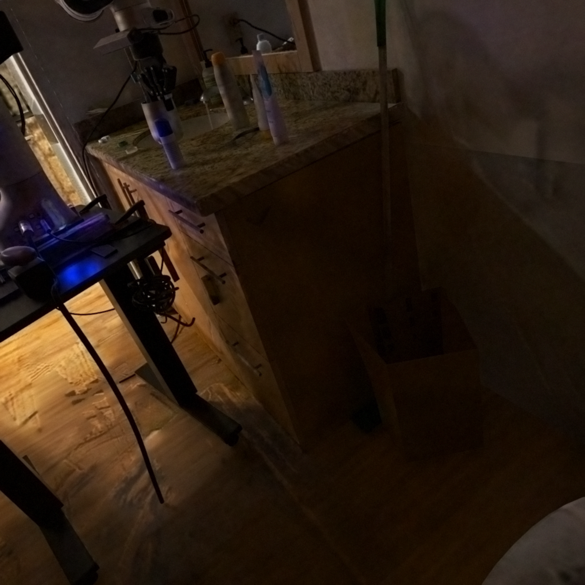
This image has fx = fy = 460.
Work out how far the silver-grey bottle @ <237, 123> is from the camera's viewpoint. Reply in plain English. Relative to the camera, the silver-grey bottle @ <237, 123> sits at a depth of 1.31m.
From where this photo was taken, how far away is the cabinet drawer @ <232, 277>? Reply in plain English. The depth of the cabinet drawer @ <232, 277> is 1.08m.
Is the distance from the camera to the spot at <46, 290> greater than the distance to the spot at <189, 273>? no
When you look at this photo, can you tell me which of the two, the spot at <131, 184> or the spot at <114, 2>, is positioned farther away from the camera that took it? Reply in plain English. Given the spot at <131, 184> and the spot at <114, 2>, the farther one from the lens is the spot at <131, 184>.
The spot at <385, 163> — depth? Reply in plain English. Along the camera's viewing axis, the spot at <385, 163> is 1.12m out.
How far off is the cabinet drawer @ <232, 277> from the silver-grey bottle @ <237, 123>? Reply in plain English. The 3D distance between the silver-grey bottle @ <237, 123> and the cabinet drawer @ <232, 277> comes to 0.50m.
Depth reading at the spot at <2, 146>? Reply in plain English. The depth at the spot at <2, 146> is 1.05m.
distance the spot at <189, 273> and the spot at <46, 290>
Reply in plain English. A straight line from the spot at <189, 273> to the spot at <46, 290> would be 0.50m long.
